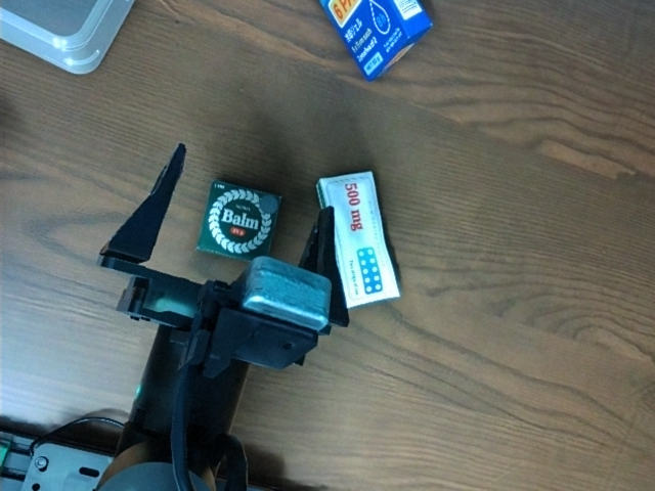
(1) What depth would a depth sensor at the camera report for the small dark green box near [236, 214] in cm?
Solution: 52.6 centimeters
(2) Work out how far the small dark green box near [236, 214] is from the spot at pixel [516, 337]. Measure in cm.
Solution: 30.9 centimeters
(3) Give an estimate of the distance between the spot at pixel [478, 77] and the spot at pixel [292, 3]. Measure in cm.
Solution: 20.5 centimeters
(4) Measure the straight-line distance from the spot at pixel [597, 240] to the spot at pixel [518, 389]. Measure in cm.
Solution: 18.1 centimeters
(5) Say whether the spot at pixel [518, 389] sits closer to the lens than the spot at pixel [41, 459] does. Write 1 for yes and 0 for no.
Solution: 0
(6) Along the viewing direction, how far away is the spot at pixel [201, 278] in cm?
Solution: 54.2 centimeters
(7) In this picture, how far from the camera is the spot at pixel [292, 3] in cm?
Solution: 58.2 centimeters
